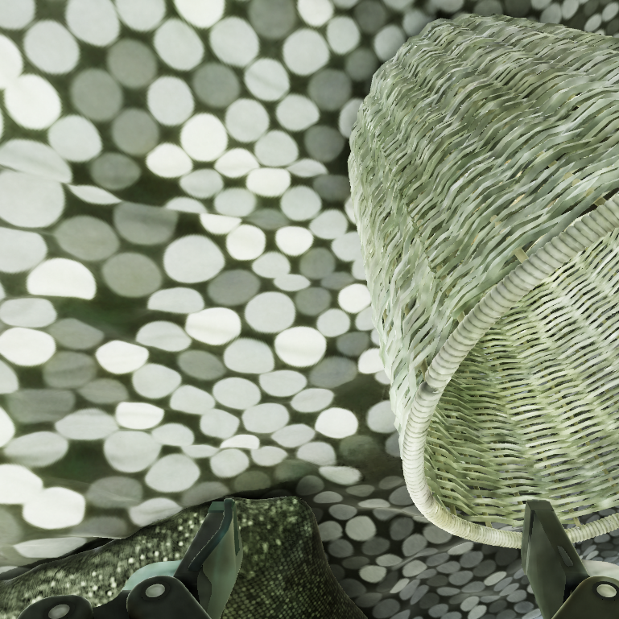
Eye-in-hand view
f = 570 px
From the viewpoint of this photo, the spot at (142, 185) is 44.2 centimeters away.
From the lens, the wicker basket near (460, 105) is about 29.6 centimeters away.
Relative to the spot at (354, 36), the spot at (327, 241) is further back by 7.6 centimeters.
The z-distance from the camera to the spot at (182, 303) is 52.0 centimeters.
